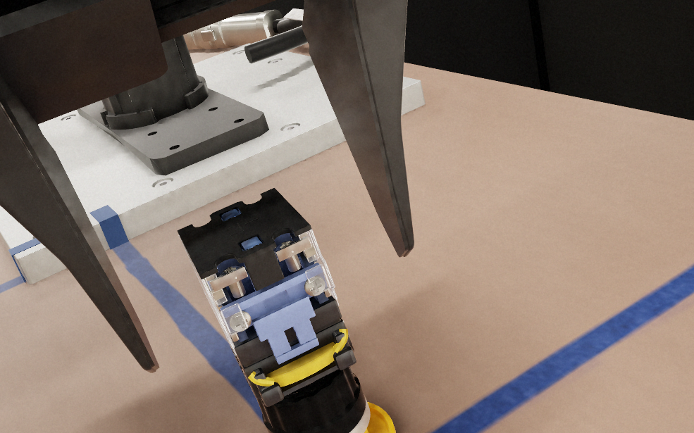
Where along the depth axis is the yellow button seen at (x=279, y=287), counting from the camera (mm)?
Its depth is about 193 mm.

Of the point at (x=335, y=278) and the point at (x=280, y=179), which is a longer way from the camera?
The point at (x=280, y=179) is the farther one.

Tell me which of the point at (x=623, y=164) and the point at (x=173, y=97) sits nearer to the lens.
I'd say the point at (x=623, y=164).

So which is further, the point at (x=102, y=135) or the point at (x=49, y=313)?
The point at (x=102, y=135) sits farther back.

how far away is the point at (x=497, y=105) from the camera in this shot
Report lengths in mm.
That's 460 mm.

